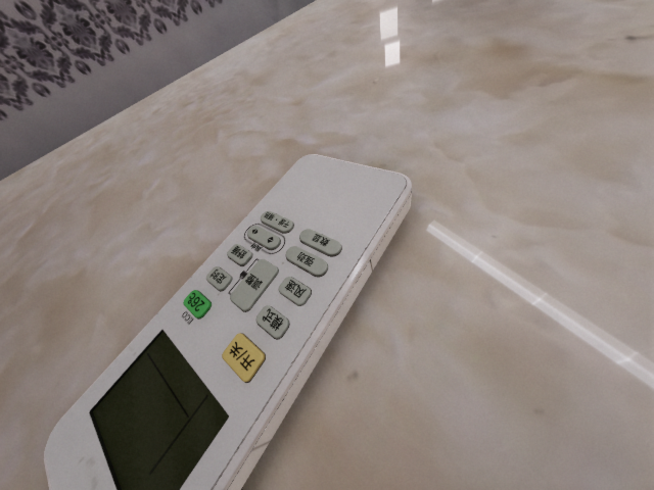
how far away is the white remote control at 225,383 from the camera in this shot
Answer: 0.056 metres
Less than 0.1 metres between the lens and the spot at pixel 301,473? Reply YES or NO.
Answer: YES
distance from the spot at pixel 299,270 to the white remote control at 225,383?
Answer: 0.035 metres
